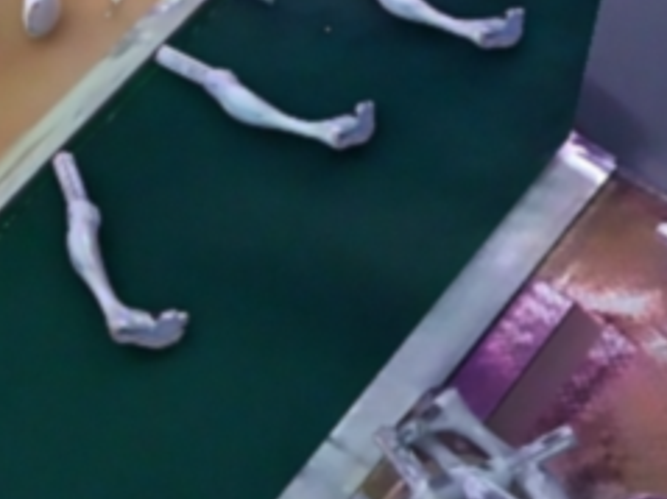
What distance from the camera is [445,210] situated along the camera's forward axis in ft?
5.252

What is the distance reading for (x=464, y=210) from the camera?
5.252 ft

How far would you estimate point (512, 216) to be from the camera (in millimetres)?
1581

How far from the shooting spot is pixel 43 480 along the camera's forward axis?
1.449m

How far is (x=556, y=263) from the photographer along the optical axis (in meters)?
1.549

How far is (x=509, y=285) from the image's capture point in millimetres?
1542

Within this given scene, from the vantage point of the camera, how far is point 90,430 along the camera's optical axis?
1.476 meters

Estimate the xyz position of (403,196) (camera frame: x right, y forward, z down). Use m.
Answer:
(0.069, 1.610, -0.053)

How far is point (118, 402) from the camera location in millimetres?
1491

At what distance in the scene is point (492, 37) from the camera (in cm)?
167.0
